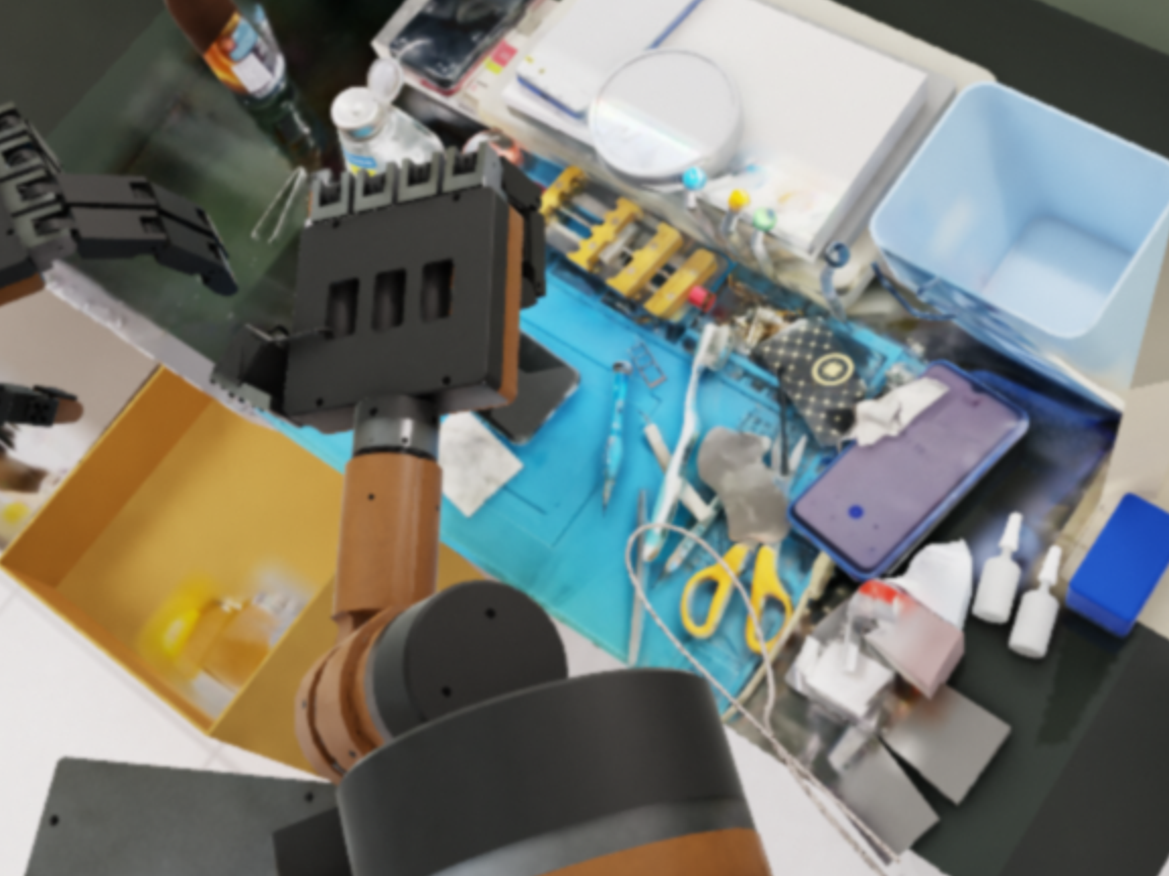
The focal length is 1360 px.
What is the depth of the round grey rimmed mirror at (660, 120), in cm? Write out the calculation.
Actual span ≈ 11.0 cm
Opposite edges: (594, 149), (738, 87)
Span in pixels = √((738 - 594)² + (149 - 87)²) = 157 px
Distance = focal length × actual span / span in pixels = 1360 × 11.0 / 157 = 95.3 cm
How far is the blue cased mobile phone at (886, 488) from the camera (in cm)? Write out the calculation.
Actual span ≈ 16.2 cm
Opposite edges: (824, 551), (988, 387)
Span in pixels = √((988 - 824)² + (551 - 387)²) = 232 px
Distance = focal length × actual span / span in pixels = 1360 × 16.2 / 232 = 95.0 cm
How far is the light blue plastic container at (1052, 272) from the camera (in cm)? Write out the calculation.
Actual span ≈ 16.6 cm
Opposite edges: (982, 344), (1089, 123)
Span in pixels = √((1089 - 982)² + (344 - 123)²) = 246 px
Distance = focal length × actual span / span in pixels = 1360 × 16.6 / 246 = 91.8 cm
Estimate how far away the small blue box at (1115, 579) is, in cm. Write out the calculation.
Actual span ≈ 8.6 cm
Opposite edges: (1091, 620), (1159, 507)
Span in pixels = √((1159 - 1091)² + (620 - 507)²) = 132 px
Distance = focal length × actual span / span in pixels = 1360 × 8.6 / 132 = 88.6 cm
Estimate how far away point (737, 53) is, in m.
1.004
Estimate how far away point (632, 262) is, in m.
1.031
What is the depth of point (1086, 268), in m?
0.989
